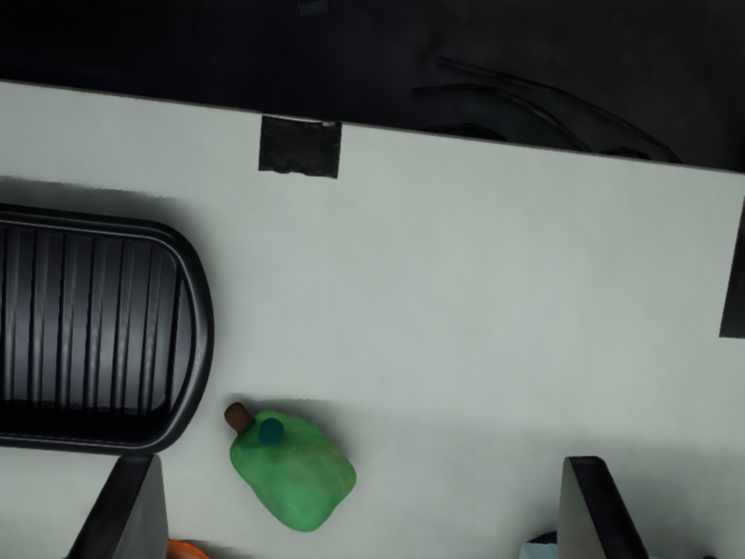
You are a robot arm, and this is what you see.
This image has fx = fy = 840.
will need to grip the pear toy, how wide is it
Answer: about 2.3 inches
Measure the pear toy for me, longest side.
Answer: about 3.8 inches
